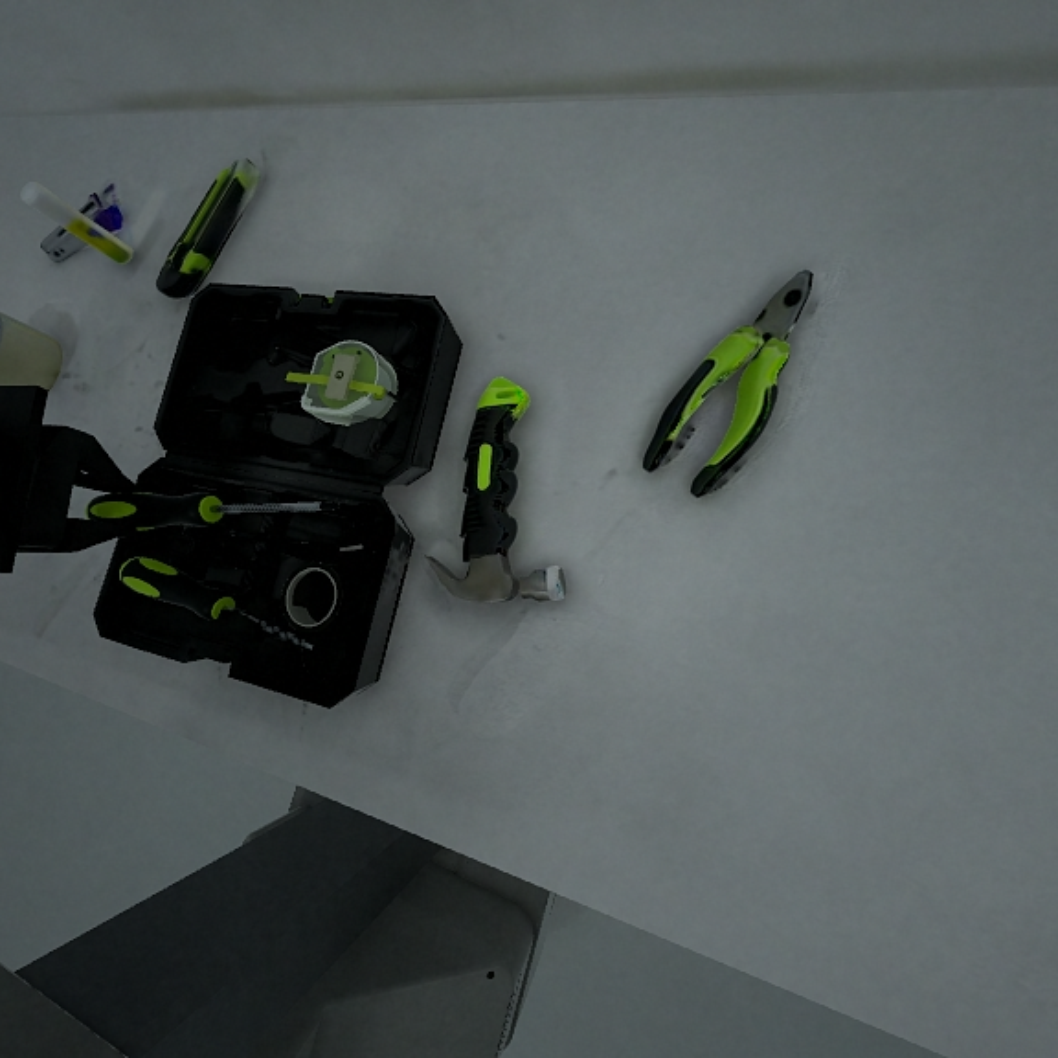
What width must the gripper clear to close on the tape measure? 7.2 cm
Please report the distance between the lens and the tape measure. 34.6 cm
Find the distance between the glue stick at [92, 230] and the camera. 45.0 cm
